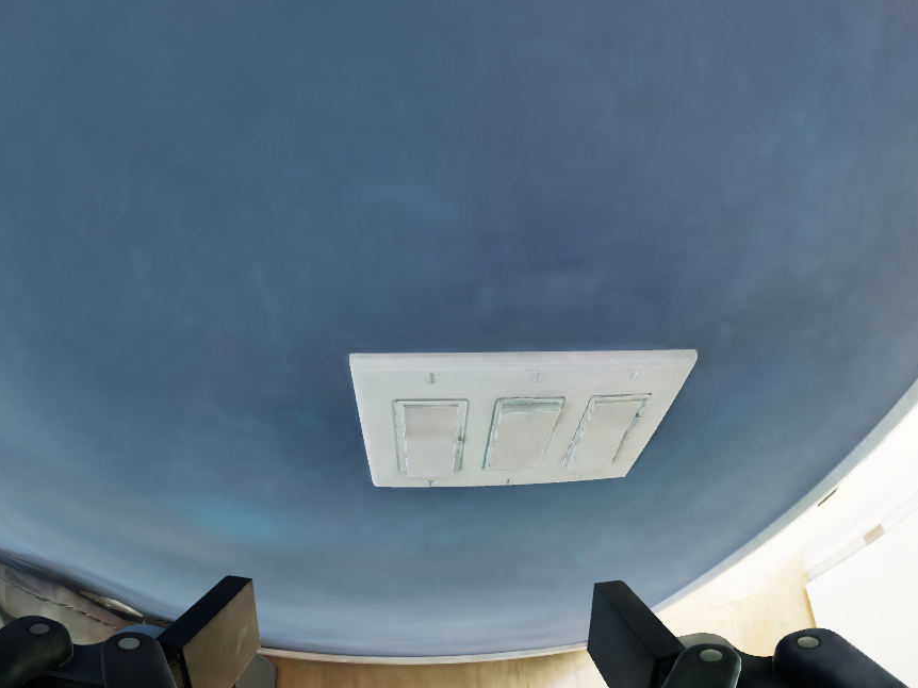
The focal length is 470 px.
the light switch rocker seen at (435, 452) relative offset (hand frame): Right: 0 centimetres / up: 2 centimetres / forward: 12 centimetres
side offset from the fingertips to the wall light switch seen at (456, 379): Right: 1 centimetre
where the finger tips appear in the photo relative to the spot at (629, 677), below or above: Above
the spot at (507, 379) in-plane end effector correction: Right: 3 centimetres / up: 6 centimetres
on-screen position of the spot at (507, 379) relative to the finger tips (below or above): Above
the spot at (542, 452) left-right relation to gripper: Right
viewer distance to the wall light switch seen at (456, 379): 20 centimetres
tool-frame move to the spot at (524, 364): Right: 4 centimetres / up: 7 centimetres / forward: 8 centimetres
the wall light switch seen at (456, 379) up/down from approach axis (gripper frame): Up: 6 centimetres
